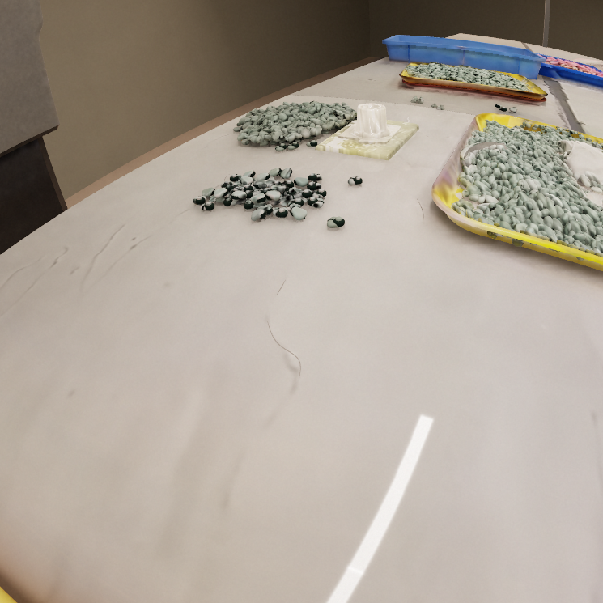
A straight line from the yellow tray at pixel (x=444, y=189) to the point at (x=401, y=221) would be 0.045m long.
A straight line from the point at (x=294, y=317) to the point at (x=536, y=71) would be 0.843m long.
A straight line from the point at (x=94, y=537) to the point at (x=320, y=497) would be 0.078m long.
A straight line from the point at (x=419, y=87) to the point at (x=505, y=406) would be 0.539m long.
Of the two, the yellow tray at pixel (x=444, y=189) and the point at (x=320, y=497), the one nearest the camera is the point at (x=320, y=497).
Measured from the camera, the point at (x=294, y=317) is 0.173m away.
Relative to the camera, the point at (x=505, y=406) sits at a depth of 0.128m.
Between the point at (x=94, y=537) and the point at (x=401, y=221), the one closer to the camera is the point at (x=94, y=537).
